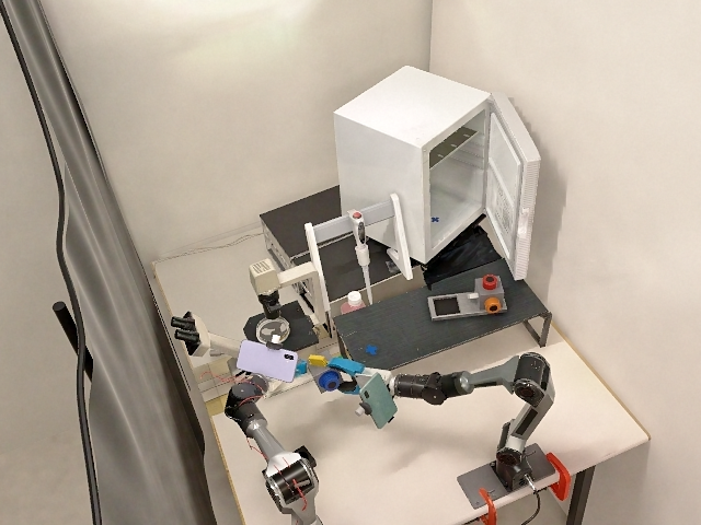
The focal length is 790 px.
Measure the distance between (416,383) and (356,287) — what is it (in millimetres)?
543

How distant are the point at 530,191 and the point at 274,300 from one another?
749mm

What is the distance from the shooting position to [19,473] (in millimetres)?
3101

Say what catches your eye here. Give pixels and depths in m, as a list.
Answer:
- white incubator (410,123): 2.199 m
- cube (315,371): 2.071 m
- white pipette stand (383,207): 2.275 m
- grey rectangular apparatus (483,301): 2.257 m
- beige microscope (264,270): 2.083 m
- black bench (392,342): 2.241 m

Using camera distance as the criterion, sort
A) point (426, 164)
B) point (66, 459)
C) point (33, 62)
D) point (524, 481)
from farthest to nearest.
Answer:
1. point (66, 459)
2. point (426, 164)
3. point (524, 481)
4. point (33, 62)

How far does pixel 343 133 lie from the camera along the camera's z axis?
90.41 inches

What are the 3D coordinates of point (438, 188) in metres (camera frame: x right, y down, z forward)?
(0.292, -0.245, 2.601)

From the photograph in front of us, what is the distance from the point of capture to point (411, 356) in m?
2.20

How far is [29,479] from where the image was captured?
3.08 m

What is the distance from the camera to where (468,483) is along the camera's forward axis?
2068 mm

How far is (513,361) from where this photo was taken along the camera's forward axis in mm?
1809

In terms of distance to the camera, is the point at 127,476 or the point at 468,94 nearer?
the point at 127,476

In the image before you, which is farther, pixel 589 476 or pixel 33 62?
pixel 589 476

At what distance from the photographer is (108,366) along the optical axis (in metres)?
1.48

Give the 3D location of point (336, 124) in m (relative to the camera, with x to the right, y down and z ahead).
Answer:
(-0.040, -0.404, 2.292)

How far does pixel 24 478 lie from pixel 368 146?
196.4cm

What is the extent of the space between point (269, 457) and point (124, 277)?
2.674 feet

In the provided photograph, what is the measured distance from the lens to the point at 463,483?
6.790 feet
